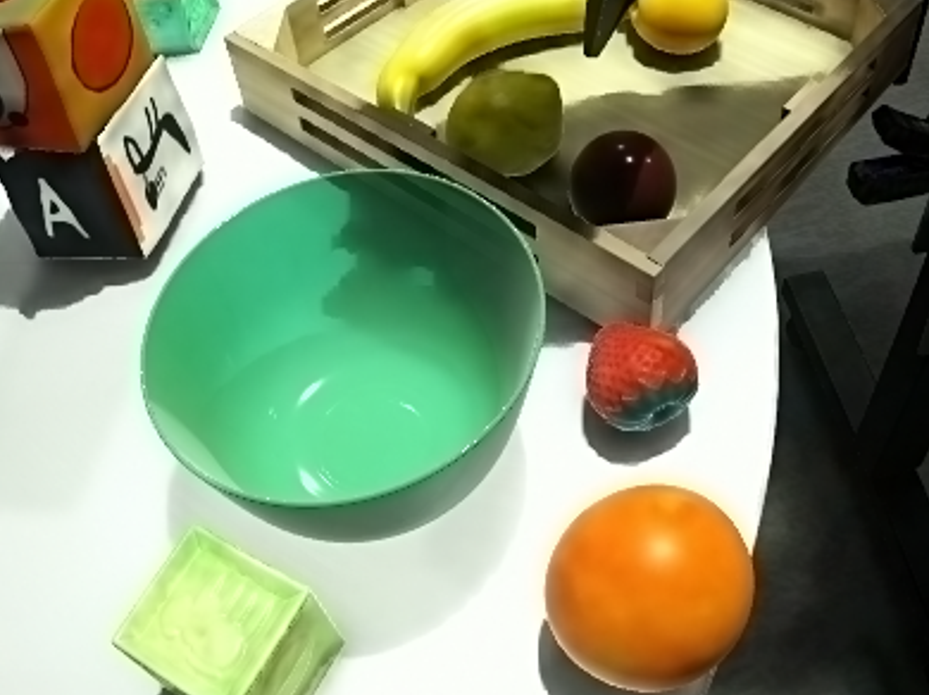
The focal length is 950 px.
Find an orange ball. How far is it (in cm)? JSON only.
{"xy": [622, 608], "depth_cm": 28.4}
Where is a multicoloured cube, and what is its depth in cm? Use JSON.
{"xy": [63, 48], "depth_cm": 36.1}
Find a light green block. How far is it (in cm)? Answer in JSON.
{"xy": [239, 660], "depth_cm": 28.3}
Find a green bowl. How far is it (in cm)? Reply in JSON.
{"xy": [408, 286], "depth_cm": 41.0}
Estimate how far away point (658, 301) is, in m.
0.403
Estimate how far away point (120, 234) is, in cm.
43.4
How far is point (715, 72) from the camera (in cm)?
55.0
